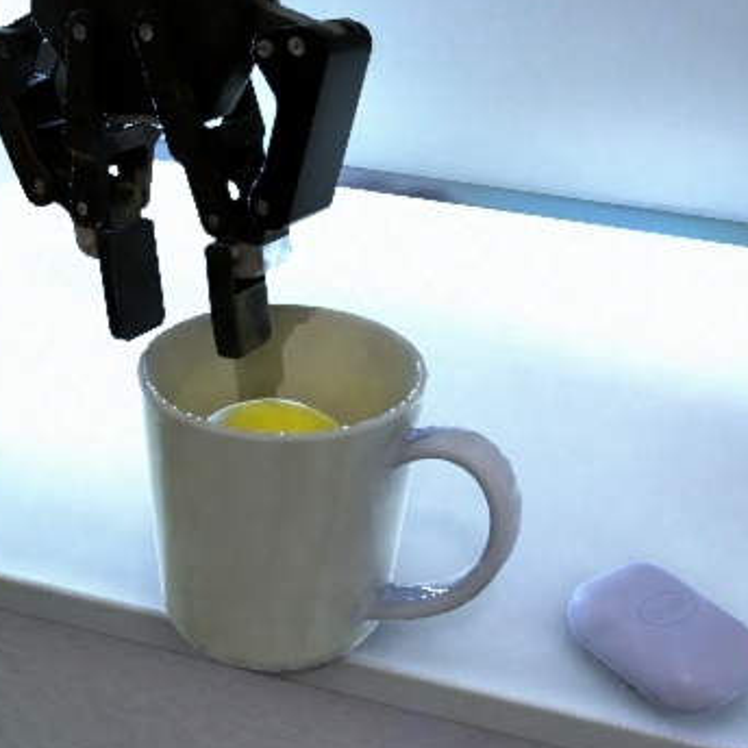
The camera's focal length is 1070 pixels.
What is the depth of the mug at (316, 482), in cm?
33.1
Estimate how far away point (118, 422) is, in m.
0.49
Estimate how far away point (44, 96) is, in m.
0.36
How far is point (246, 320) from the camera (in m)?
0.33
